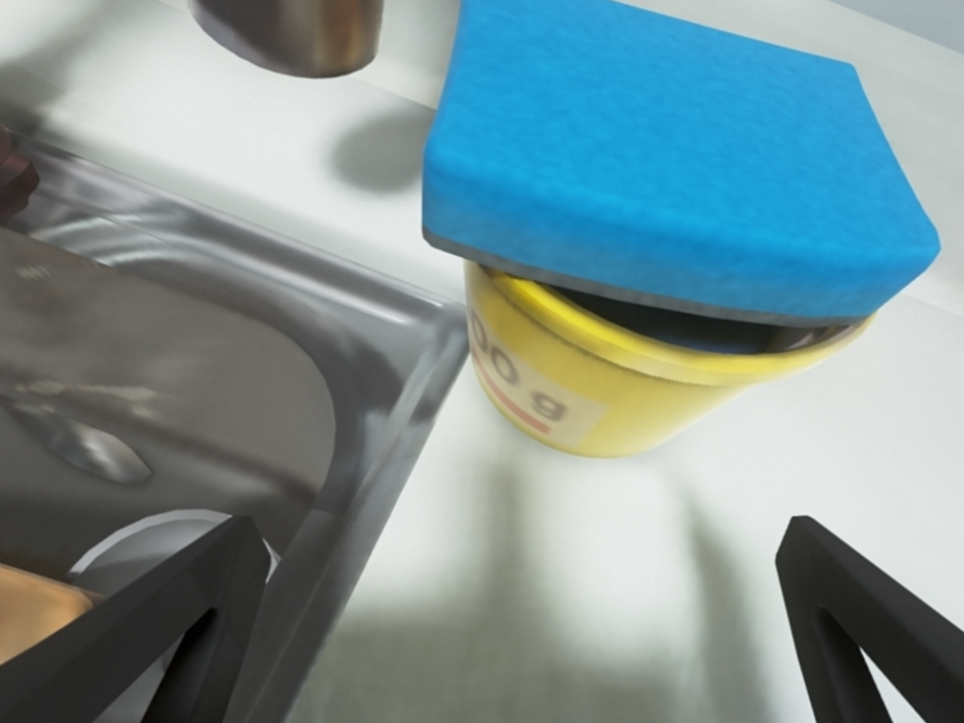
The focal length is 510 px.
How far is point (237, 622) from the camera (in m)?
0.09
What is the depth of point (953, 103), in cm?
20.9
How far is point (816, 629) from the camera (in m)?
0.09
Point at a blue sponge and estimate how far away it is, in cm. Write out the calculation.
Location: (746, 227)
Edge pixels: (437, 106), (932, 223)
Apparent size = √((932 − 437)² + (223 − 106)²) = 509 px
True size ≈ 9.4 cm
Depth = focal length × true size ÷ apparent size = 510 × 9.4 ÷ 509 = 9.4 cm
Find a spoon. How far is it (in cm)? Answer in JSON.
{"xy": [38, 423], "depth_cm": 29.9}
